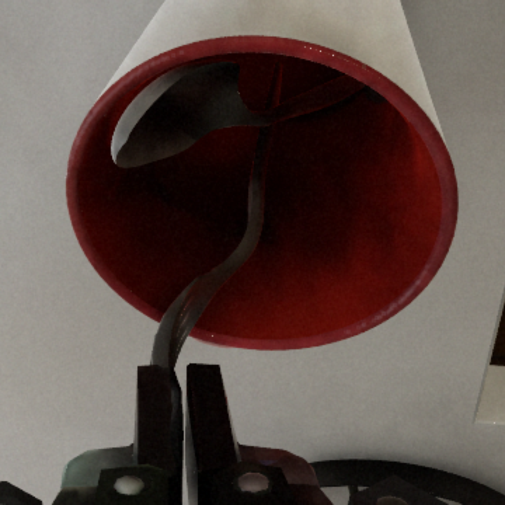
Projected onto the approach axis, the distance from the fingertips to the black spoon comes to 4.2 centimeters.
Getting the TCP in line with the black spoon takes 0.2 centimeters to the left and 4.8 centimeters up.
